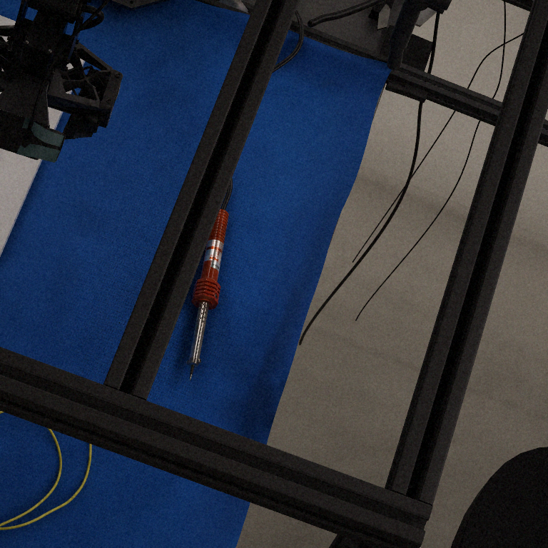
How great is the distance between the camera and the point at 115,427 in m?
0.915

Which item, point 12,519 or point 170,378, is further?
point 170,378

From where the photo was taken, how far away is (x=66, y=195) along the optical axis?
7.089ft

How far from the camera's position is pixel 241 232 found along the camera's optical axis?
218.6cm

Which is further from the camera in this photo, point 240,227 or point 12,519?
point 240,227

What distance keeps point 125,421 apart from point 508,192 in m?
0.229

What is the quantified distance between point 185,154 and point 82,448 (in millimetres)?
356

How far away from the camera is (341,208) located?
222.8 centimetres

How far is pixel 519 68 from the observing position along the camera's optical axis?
1.060 meters

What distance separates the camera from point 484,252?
1.009m

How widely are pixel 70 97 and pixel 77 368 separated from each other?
10.81 inches

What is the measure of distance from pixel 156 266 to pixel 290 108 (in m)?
1.330

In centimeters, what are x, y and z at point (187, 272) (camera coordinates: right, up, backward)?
(-3.9, 0.0, -96.0)

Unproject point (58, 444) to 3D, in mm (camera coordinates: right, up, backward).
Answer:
(-204, -162, -2022)

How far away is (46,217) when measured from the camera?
214.2cm

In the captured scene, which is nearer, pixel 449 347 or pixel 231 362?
pixel 449 347

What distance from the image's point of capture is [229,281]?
2.155 metres
